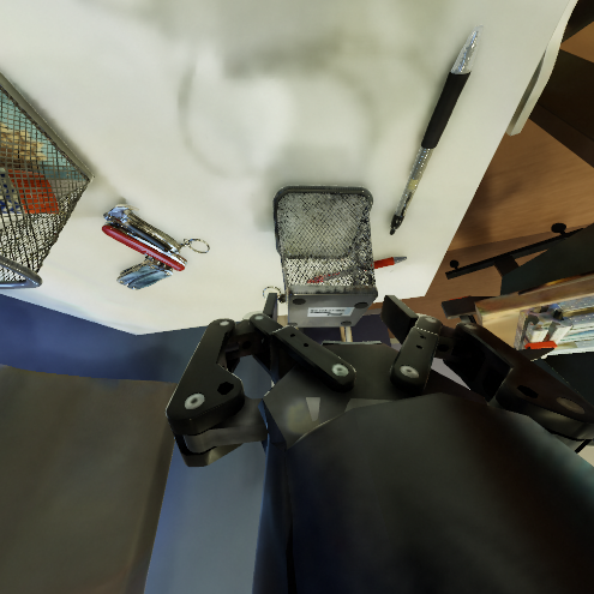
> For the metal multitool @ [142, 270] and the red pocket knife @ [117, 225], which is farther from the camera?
The metal multitool
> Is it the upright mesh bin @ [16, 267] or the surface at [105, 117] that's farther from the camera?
The surface at [105, 117]
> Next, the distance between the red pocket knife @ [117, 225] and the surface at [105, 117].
104 mm
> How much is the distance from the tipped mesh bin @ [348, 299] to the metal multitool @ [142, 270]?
283 mm
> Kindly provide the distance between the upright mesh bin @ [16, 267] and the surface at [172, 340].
652 mm
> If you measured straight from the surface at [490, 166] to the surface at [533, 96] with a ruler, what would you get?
748 mm
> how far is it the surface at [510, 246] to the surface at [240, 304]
1793 mm
